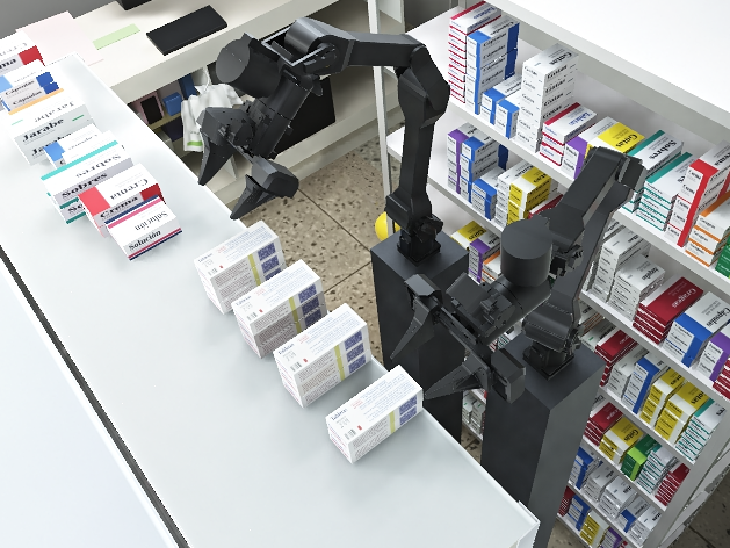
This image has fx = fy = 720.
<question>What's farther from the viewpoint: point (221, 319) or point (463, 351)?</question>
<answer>point (463, 351)</answer>
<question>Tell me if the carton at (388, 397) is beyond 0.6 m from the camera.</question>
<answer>yes</answer>
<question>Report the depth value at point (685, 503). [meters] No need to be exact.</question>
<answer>~1.9 m</answer>
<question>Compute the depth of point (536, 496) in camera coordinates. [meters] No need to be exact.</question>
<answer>~1.5 m</answer>
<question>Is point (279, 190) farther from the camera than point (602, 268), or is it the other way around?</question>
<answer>point (602, 268)</answer>
